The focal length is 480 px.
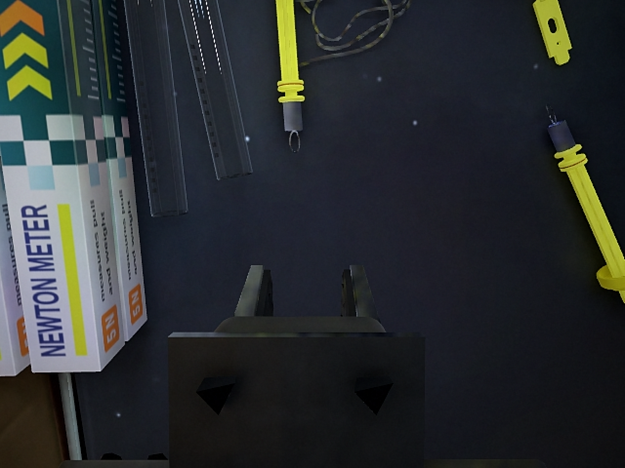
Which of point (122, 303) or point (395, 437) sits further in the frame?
point (122, 303)

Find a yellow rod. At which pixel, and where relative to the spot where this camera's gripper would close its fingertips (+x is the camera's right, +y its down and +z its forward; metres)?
(605,236), offset (0.157, -0.020, 0.099)

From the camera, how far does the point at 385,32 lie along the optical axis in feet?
0.786

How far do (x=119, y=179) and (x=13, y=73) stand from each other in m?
0.065

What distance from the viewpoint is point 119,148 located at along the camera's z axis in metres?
0.240

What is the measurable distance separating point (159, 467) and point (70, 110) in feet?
0.541

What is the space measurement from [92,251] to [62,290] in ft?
0.069

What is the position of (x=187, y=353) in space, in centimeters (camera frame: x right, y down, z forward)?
(-1.3, 1.3, 5.0)

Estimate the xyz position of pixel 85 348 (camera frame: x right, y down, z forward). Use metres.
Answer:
(-0.103, 0.052, 0.216)

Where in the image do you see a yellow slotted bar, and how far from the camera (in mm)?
(546, 7), 238 mm

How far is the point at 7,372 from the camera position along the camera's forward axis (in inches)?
8.56

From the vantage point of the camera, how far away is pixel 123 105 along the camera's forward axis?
0.809 ft

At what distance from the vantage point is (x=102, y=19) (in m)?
0.223

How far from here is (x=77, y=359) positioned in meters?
0.217

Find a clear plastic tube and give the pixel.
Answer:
[214, 91]

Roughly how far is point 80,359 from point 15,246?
0.058 m

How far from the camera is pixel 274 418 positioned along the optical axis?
1.98 inches

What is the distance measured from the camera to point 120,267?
23.9 cm

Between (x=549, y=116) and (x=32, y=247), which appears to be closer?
(x=32, y=247)

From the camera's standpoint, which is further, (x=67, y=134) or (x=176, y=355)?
(x=67, y=134)
